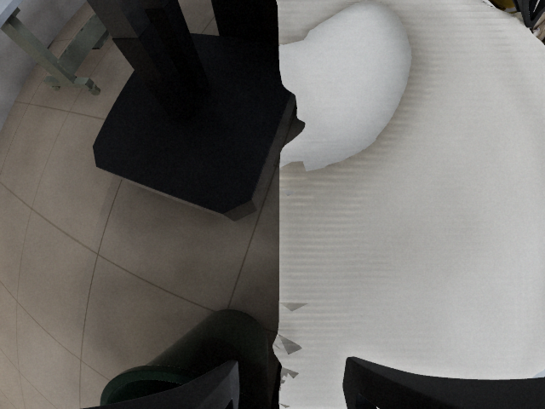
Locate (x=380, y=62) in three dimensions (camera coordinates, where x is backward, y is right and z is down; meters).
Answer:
(-0.111, 0.060, -0.079)

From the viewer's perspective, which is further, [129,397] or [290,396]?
[129,397]

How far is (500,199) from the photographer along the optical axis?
9.7 centimetres

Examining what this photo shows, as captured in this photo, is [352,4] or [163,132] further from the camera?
[163,132]

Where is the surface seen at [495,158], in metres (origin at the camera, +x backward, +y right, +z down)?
(-0.101, 0.132, -0.028)

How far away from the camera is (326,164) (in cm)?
10.4

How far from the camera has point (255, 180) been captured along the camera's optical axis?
2.138 feet

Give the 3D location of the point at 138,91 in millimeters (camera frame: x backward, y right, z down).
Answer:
(-710, -471, -396)

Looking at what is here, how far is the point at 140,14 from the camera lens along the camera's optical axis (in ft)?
1.024

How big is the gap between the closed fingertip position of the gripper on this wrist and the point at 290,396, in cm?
3.5

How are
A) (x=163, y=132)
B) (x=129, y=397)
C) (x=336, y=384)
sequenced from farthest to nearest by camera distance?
1. (x=163, y=132)
2. (x=129, y=397)
3. (x=336, y=384)

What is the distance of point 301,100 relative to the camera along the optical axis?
0.111m

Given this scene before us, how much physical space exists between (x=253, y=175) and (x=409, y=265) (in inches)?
22.83

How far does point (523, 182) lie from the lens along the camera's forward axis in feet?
0.324

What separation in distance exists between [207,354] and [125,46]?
2.104ft

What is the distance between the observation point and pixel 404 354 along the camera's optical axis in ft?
0.286

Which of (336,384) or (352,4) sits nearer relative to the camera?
(336,384)

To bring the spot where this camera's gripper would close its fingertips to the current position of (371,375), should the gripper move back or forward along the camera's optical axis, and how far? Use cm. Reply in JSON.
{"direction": "back", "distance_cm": 2.1}

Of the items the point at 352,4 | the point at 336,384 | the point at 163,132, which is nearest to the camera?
the point at 336,384

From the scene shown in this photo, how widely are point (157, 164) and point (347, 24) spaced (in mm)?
668

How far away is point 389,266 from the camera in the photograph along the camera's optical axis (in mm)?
95

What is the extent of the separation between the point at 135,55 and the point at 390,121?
53.1cm

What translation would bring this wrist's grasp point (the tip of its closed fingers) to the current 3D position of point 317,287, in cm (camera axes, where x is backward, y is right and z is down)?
(-2.6, 1.1, -2.5)

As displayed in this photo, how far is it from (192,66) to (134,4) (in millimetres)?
288

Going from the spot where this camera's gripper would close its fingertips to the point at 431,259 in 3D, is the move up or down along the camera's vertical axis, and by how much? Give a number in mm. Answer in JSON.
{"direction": "up", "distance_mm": 34}

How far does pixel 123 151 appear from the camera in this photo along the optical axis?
0.672m

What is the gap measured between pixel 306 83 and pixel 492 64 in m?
0.166
